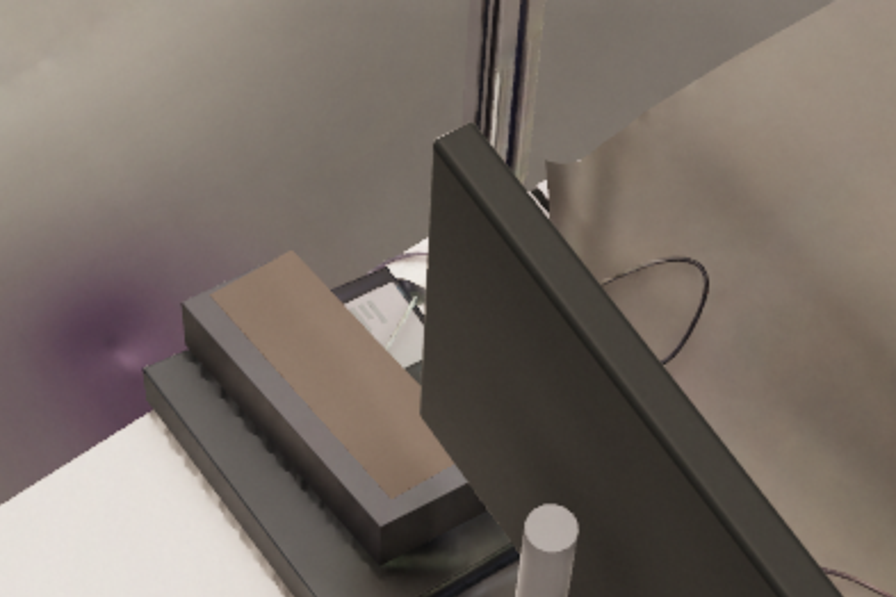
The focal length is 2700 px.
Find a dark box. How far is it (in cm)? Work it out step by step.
Pixel: (265, 320)
Edges: (227, 280), (447, 530)
Span in pixels = sqrt((447 - 227)^2 + (530 - 280)^2) = 333 px
Actual span ≈ 25.4 cm
Depth = focal length * actual span / span in pixels = 2700 * 25.4 / 333 = 205.9 cm
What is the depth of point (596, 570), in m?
1.684
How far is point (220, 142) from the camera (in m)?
3.134
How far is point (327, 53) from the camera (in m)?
3.199
